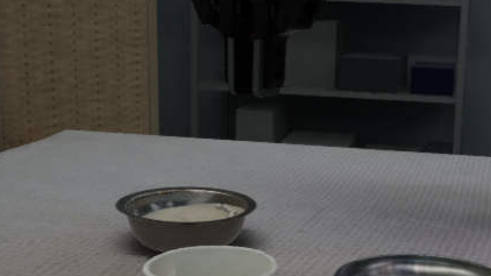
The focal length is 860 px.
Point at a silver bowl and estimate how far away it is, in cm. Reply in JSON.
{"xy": [146, 202], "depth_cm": 86.3}
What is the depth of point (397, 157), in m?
1.307
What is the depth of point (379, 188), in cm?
110.2
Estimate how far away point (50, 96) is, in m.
1.600
